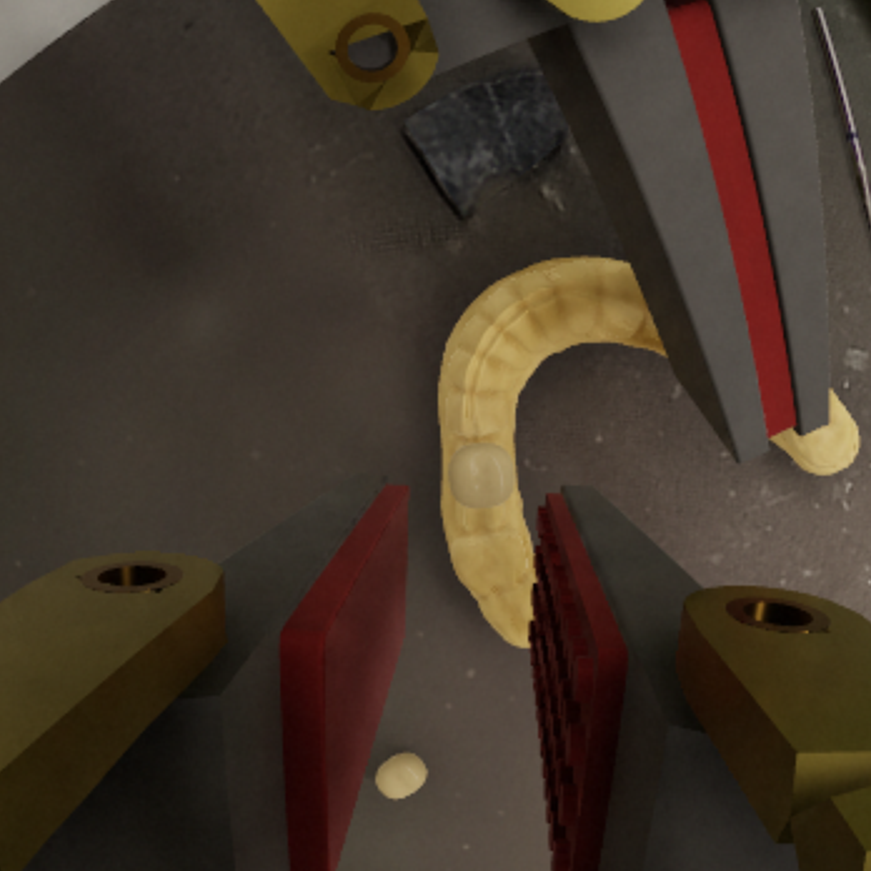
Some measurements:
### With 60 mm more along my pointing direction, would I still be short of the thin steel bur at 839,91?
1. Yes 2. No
2.

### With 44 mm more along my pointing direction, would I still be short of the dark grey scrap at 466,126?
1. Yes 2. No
2.

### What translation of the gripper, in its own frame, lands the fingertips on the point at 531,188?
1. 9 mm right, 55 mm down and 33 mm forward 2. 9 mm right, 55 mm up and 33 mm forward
2.

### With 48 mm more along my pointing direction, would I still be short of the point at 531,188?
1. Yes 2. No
2.

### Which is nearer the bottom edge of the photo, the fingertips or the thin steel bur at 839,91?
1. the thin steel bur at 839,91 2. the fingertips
2.

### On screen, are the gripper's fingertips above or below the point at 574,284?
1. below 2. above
1.

